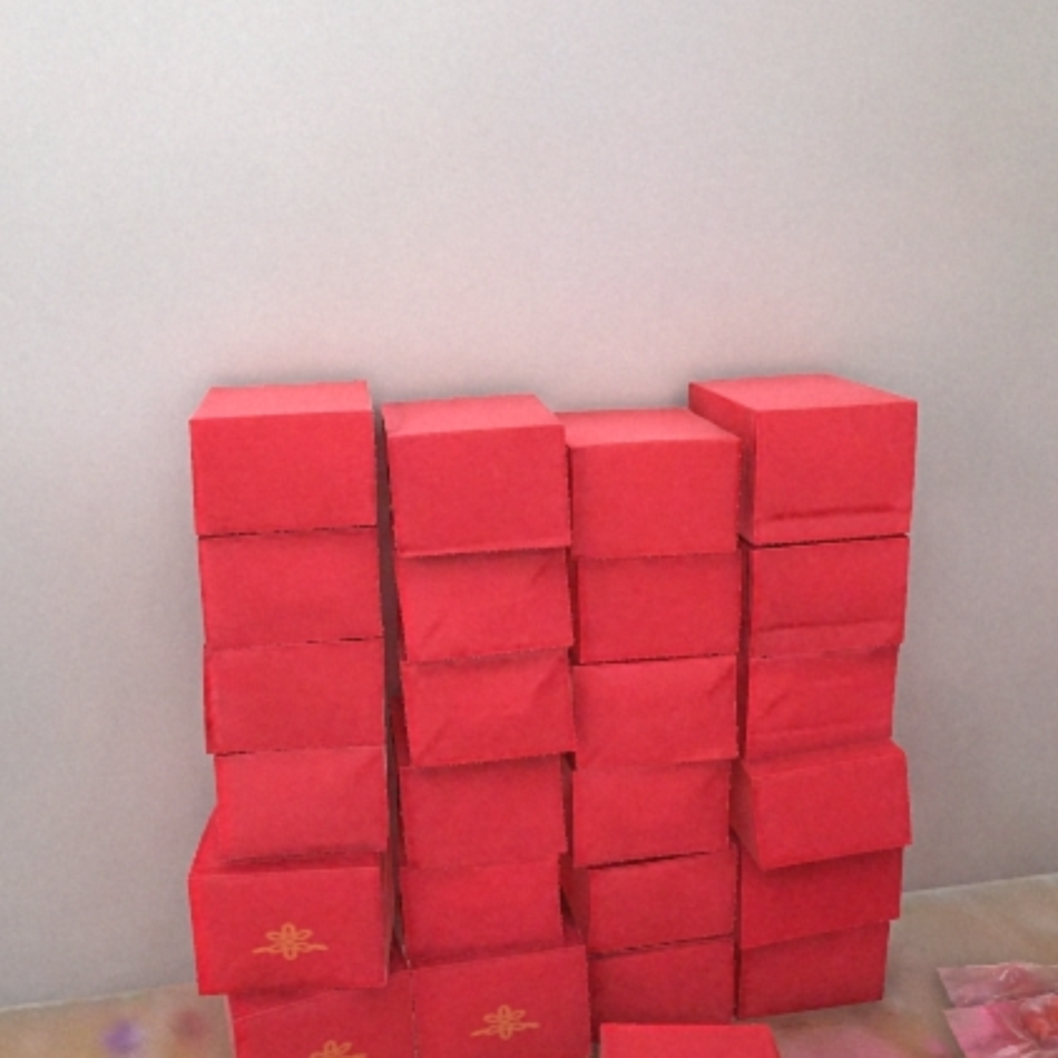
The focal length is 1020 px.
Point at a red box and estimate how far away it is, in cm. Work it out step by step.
Location: (476, 807)
Edges: (397, 784), (560, 765)
Apparent span = sqrt((560 - 397)^2 + (784 - 765)^2) = 164 px
Physical span: about 6.7 cm
Depth = focal length * physical span / apparent span = 1020 * 6.7 / 164 = 41.7 cm
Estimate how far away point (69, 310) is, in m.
0.419
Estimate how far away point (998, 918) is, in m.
0.516
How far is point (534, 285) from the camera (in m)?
0.438
